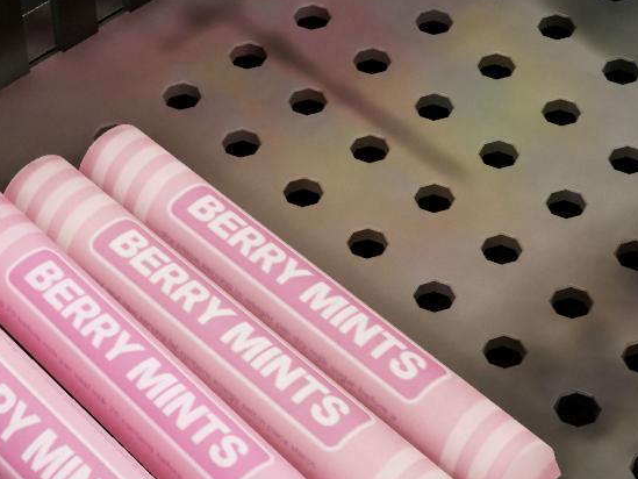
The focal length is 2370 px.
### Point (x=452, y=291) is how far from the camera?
It's about 0.513 metres away.

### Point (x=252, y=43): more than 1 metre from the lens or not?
No

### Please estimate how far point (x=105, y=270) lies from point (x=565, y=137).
Around 0.118 metres, point to point.

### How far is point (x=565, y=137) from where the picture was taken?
About 0.545 metres.

